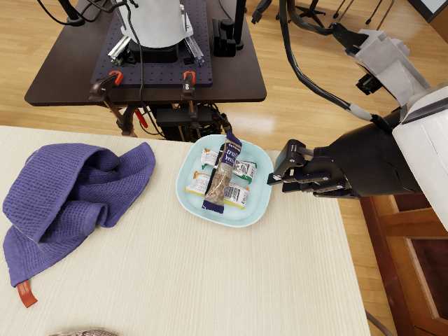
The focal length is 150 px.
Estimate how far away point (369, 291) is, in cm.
86.4
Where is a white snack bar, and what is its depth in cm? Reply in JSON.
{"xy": [240, 167], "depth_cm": 32.1}
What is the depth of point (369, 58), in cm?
13.9
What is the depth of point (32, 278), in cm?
24.7
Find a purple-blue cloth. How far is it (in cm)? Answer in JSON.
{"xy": [66, 214], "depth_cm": 24.0}
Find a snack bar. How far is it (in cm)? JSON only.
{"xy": [213, 198], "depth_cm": 26.8}
